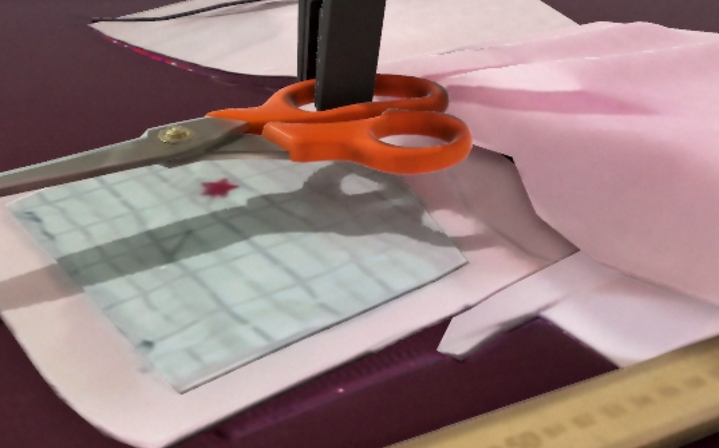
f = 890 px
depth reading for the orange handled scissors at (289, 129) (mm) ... 318
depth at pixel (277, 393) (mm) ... 246
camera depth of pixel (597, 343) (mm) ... 278
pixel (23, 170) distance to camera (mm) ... 283
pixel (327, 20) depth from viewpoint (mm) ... 332
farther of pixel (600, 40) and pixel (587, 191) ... pixel (600, 40)
